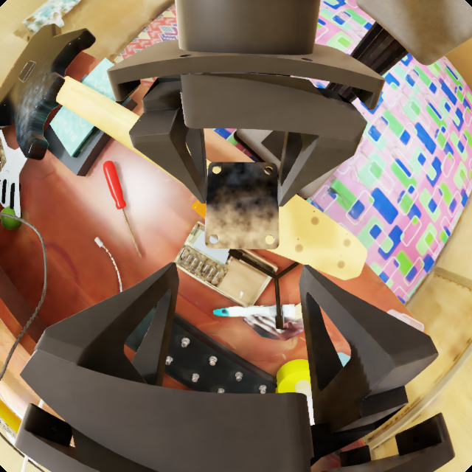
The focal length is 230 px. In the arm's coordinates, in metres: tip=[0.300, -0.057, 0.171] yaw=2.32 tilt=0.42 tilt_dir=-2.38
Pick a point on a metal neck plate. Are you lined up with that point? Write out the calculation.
Metal neck plate: pixel (254, 216)
Spot straight below the gripper: (240, 235)
Error right in the picture ≈ 0.009 m
Error up in the picture ≈ 0.027 m
Picture right, in the arm's axes = (cos(yaw), sin(yaw)) = (cos(2.32), sin(2.32)) = (-0.681, 0.732)
Picture up, in the arm's axes = (-sin(yaw), cos(yaw)) = (-0.732, -0.681)
Move = error right × picture right + error up × picture up = 0.009 × (-0.681, 0.732) + 0.027 × (-0.732, -0.681) = (-0.026, -0.012) m
New position = tip + move = (0.300, -0.057) + (-0.026, -0.012) = (0.274, -0.069) m
Distance to move = √((-0.026)² + (-0.012)²) = 0.029 m
Lined up (within 0.02 m)? 0.029 ≥ 0.02, so no
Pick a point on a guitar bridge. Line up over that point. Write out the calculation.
Guitar bridge: pixel (200, 265)
Spot straight below the gripper: (240, 235)
Error right in the picture ≈ -0.067 m
Error up in the picture ≈ -0.068 m
Picture right, in the arm's axes = (cos(yaw), sin(yaw)) = (cos(2.32), sin(2.32)) = (-0.681, 0.732)
Picture up, in the arm's axes = (-sin(yaw), cos(yaw)) = (-0.732, -0.681)
Move = error right × picture right + error up × picture up = -0.067 × (-0.681, 0.732) + (-0.068) × (-0.732, -0.681) = (0.095, -0.003) m
New position = tip + move = (0.300, -0.057) + (0.095, -0.003) = (0.395, -0.060) m
Distance to move = √(0.095² + (-0.003)²) = 0.095 m
Lined up before the move (within 0.02 m)? 0.095 ≥ 0.02, so no
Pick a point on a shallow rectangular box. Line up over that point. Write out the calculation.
Shallow rectangular box: pixel (243, 290)
Spot straight below the gripper: (240, 235)
Error right in the picture ≈ 0.006 m
Error up in the picture ≈ -0.113 m
Picture right, in the arm's axes = (cos(yaw), sin(yaw)) = (cos(2.32), sin(2.32)) = (-0.681, 0.732)
Picture up, in the arm's axes = (-sin(yaw), cos(yaw)) = (-0.732, -0.681)
Move = error right × picture right + error up × picture up = 0.006 × (-0.681, 0.732) + (-0.113) × (-0.732, -0.681) = (0.079, 0.081) m
New position = tip + move = (0.300, -0.057) + (0.079, 0.081) = (0.379, 0.024) m
Distance to move = √(0.079² + 0.081²) = 0.113 m
Lined up before the move (within 0.02 m)? 0.113 ≥ 0.02, so no
